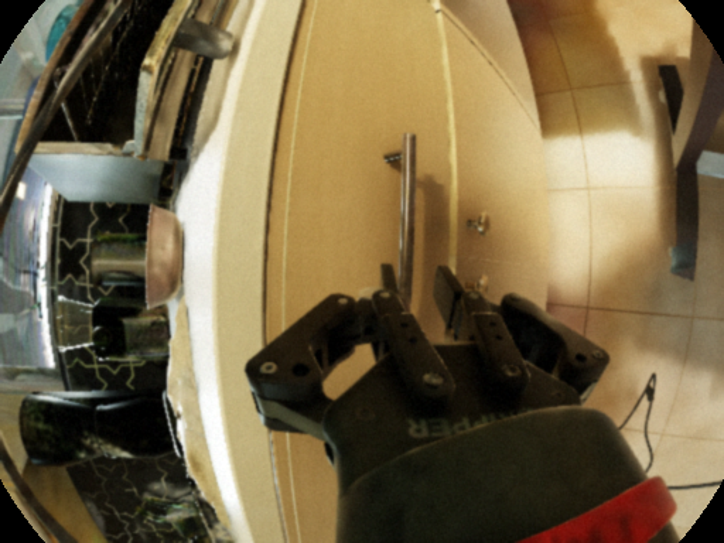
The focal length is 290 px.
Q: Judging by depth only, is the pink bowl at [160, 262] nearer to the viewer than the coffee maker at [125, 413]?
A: yes
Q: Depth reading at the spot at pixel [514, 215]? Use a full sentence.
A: The depth of the spot at pixel [514, 215] is 459 mm.
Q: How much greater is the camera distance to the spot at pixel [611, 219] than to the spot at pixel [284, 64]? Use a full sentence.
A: Taking the spot at pixel [284, 64] as the reference, the spot at pixel [611, 219] is farther away by 456 mm.
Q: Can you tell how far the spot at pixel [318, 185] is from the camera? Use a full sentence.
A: The z-distance from the camera to the spot at pixel [318, 185] is 195 mm.
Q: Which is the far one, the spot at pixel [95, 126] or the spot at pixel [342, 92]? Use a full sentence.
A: Of the spot at pixel [95, 126] and the spot at pixel [342, 92], the more remote from the camera is the spot at pixel [95, 126].
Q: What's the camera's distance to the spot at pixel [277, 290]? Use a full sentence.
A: Looking through the camera, the spot at pixel [277, 290] is about 178 mm away.
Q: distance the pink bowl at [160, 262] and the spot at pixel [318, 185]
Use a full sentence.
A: Between the pink bowl at [160, 262] and the spot at pixel [318, 185], the distance is 173 mm.
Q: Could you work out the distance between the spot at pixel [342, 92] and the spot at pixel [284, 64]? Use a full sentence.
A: The 3D distance between the spot at pixel [342, 92] and the spot at pixel [284, 64] comes to 56 mm.
